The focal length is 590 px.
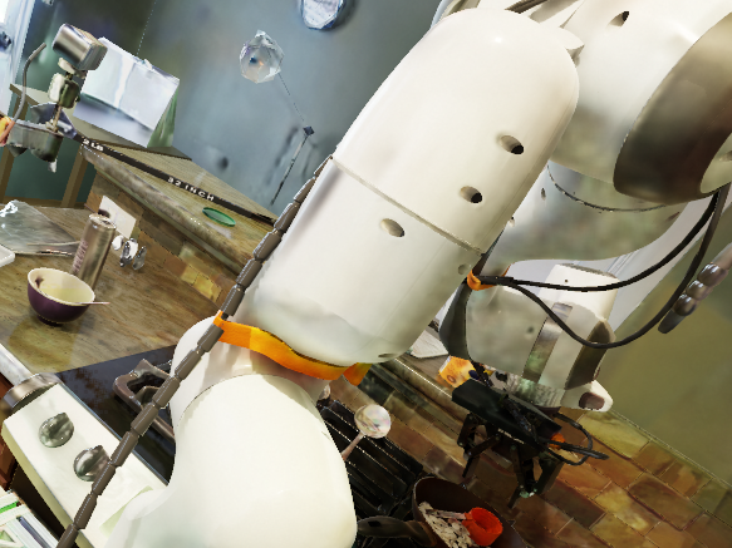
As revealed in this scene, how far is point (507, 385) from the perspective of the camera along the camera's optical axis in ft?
2.798

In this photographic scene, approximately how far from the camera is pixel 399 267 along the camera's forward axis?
34.7 cm

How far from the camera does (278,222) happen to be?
0.383 metres

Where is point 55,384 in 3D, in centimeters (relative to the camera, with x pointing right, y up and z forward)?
(-45.4, -15.5, 76.6)

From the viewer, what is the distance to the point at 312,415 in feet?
1.273

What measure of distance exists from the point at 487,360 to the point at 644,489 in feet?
1.796

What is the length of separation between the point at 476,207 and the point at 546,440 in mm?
447

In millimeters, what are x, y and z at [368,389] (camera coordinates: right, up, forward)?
(-7, -249, 1256)

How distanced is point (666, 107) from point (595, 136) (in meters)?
0.036

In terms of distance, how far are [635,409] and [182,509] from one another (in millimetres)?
966

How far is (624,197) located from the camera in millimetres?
530

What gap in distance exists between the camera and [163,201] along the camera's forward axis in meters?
1.342

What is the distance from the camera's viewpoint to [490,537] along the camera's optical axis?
90.9 cm

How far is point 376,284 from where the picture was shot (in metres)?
0.347

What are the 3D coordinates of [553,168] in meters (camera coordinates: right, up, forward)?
(0.140, 0.077, 0.564)

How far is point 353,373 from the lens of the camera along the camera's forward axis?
0.447m

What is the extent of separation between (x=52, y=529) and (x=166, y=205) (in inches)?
31.26
